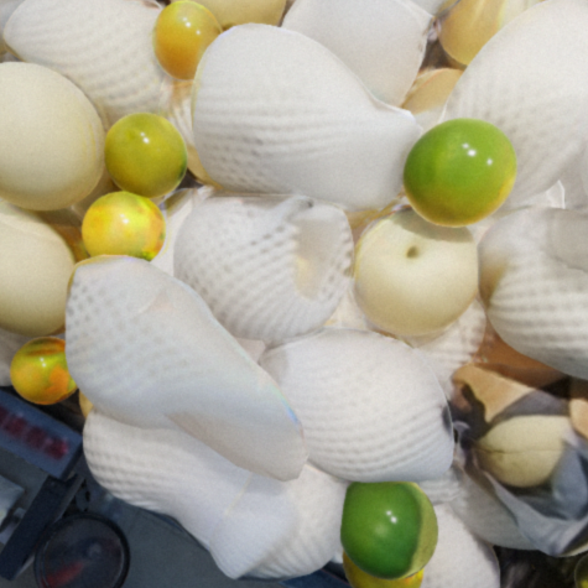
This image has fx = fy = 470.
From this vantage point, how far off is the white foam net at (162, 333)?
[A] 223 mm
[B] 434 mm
A
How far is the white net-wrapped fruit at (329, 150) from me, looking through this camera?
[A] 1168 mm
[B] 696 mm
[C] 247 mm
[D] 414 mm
C
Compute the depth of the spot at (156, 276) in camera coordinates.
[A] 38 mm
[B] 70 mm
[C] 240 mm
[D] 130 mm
C
